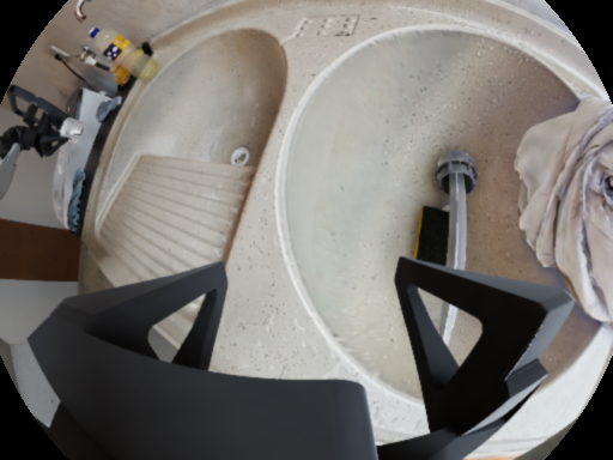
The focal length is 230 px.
hand lateral shift for the long light-grey rod at column 457, row 185: 9.9 inches right.
hand lateral shift for point column 425, row 89: 7.8 inches right.
hand lateral shift for point column 378, row 189: 4.8 inches right.
hand lateral shift for point column 339, row 104: 1.7 inches right.
point column 425, row 89 vertical alignment error from the gripper axis, hand camera: 6.3 inches up.
fingertip approach offset of the long light-grey rod at column 457, row 185: 9.2 inches.
